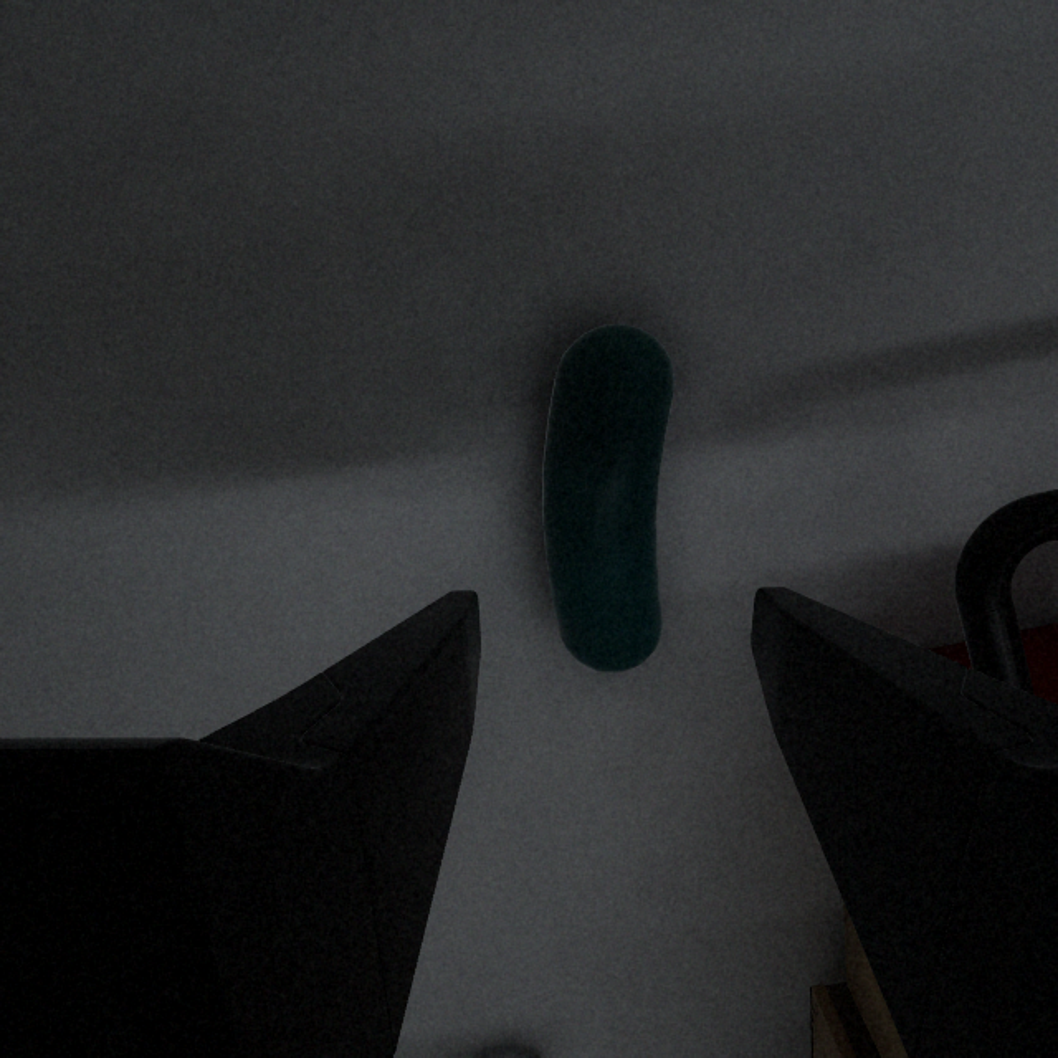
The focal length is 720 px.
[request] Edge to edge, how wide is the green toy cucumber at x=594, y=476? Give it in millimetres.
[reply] 23 millimetres
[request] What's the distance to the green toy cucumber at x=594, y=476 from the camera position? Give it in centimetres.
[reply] 13.4 centimetres
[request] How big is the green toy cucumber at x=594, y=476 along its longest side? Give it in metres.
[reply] 0.072 metres
